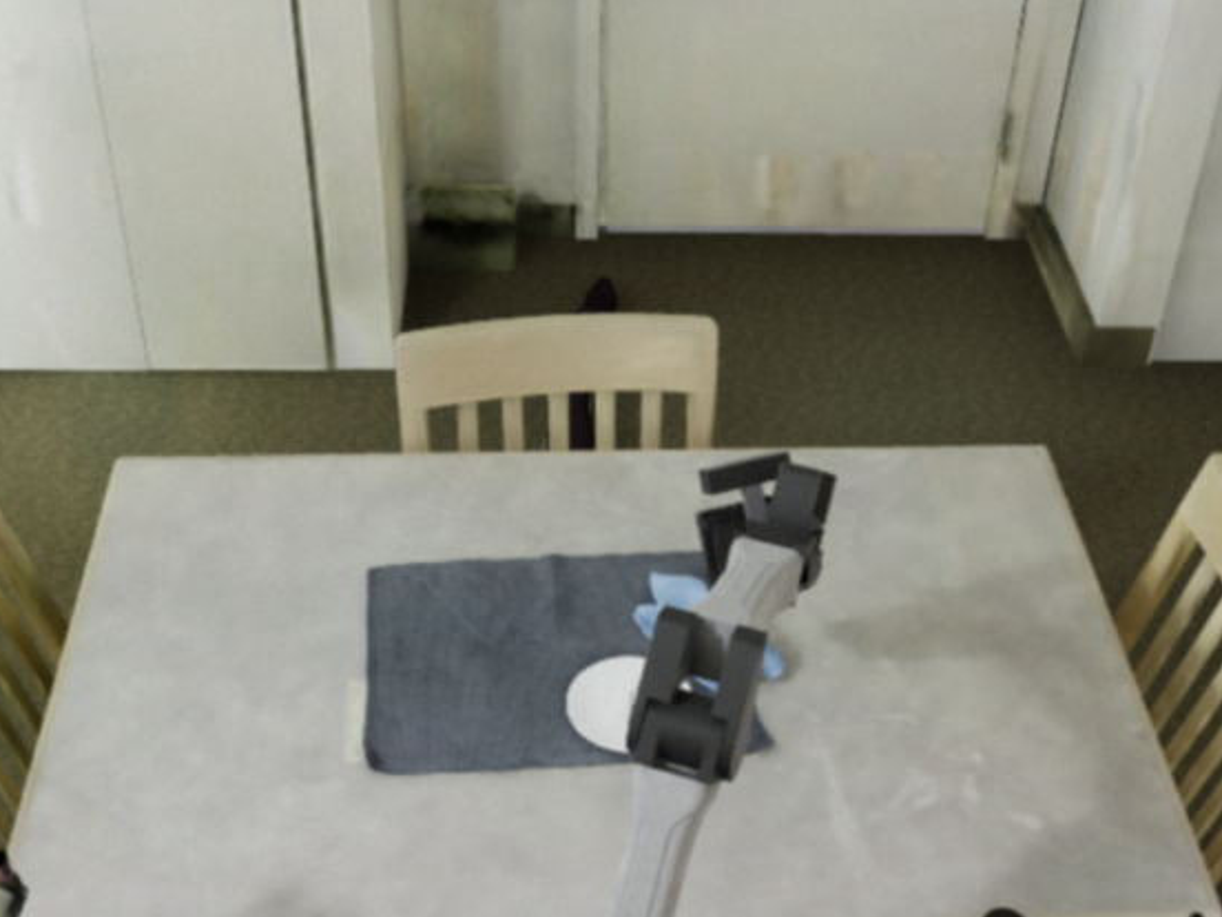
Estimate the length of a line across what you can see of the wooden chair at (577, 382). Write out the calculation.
Physical size ≈ 41.4 cm
Opposite edges: (398, 385), (717, 380)
Apparent size = √((717 - 398)² + (385 - 380)²) = 319 px
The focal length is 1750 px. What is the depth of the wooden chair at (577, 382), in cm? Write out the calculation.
Depth = focal length × physical size / apparent size = 1750 × 41.4 / 319 = 227.1 cm
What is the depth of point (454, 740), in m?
1.869
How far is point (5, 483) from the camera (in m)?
3.328
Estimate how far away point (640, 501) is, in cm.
219.0
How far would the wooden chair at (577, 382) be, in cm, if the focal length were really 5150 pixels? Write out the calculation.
Depth = focal length × physical size / apparent size = 5150 × 41.4 / 319 = 668.4 cm
